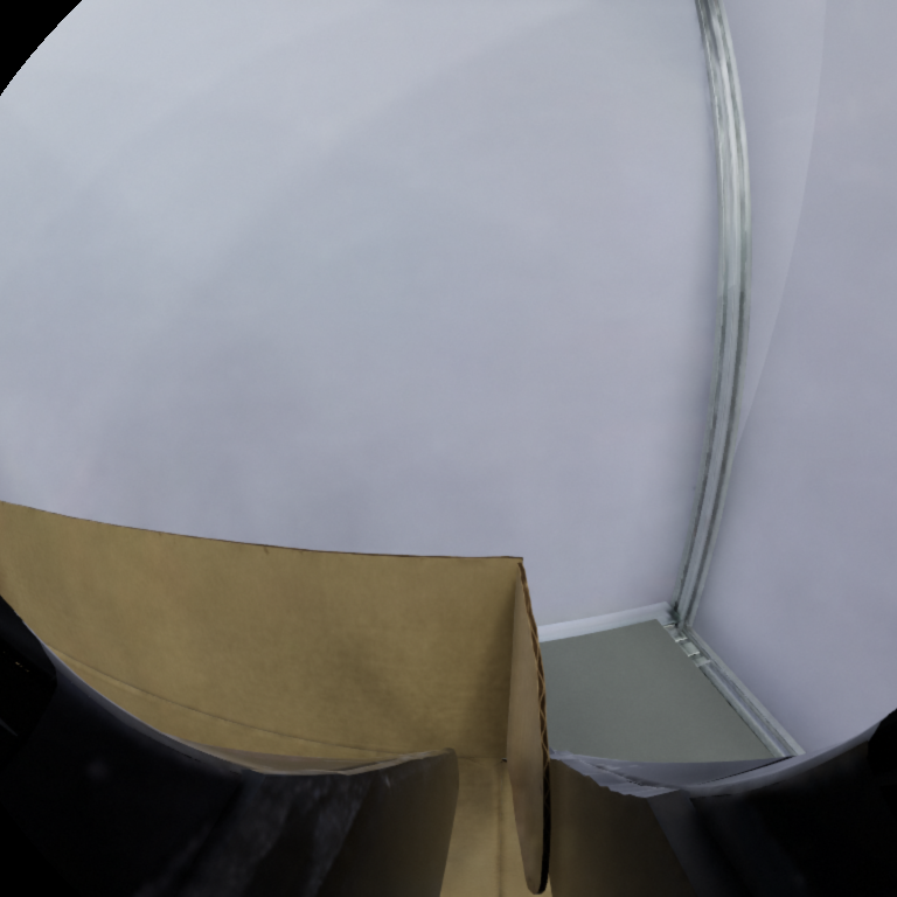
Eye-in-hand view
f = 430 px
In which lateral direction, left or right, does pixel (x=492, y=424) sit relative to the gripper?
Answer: left
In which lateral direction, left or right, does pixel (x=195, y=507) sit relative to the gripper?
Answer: left
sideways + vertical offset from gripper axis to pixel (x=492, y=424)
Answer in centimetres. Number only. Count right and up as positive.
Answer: [-1.1, 5.3]
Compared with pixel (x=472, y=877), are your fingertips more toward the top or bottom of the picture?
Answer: top
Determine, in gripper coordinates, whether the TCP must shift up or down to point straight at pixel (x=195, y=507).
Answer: down
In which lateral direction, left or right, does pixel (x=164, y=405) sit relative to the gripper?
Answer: left
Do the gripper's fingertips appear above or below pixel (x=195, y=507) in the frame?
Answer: below
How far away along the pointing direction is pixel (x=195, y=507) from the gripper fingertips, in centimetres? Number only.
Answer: 29.4
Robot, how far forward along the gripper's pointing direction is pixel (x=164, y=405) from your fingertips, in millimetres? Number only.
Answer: 267
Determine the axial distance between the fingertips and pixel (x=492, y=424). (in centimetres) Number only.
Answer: 35.3
